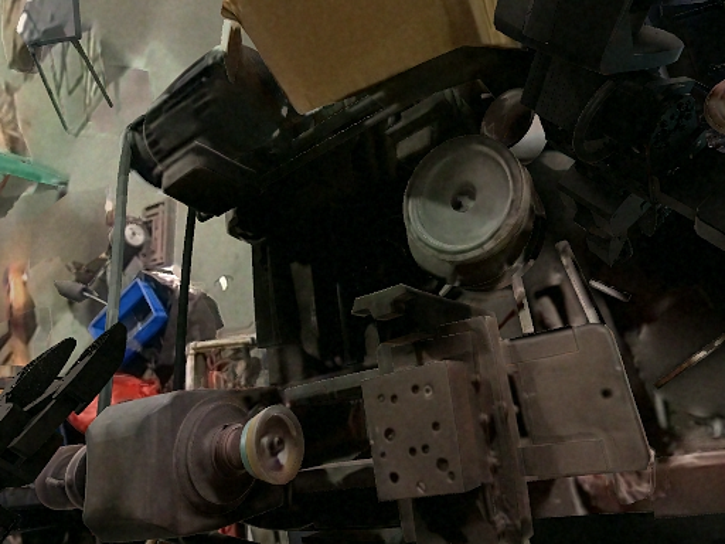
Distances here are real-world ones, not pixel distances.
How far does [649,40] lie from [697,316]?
15.29 inches

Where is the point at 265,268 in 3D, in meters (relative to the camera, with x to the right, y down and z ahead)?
(-0.182, -0.007, 0.911)

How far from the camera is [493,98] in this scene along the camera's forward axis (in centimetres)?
73.7

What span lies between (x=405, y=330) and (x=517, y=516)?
0.192 metres

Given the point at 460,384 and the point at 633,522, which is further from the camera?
the point at 633,522

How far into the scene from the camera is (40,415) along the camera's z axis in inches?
16.08

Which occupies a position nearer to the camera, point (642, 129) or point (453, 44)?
point (642, 129)

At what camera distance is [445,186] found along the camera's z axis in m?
0.638

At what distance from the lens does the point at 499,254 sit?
1.999ft

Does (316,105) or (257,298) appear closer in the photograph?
(316,105)

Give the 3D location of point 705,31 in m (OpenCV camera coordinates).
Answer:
(0.408, -0.285, 0.576)

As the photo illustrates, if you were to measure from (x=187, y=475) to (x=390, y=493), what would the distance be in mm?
216

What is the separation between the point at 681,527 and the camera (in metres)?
0.753

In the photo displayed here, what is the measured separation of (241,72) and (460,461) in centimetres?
56.2

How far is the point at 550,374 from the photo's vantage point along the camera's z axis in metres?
0.468

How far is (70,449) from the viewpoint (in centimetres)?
71.0

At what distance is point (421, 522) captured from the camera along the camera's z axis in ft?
1.536
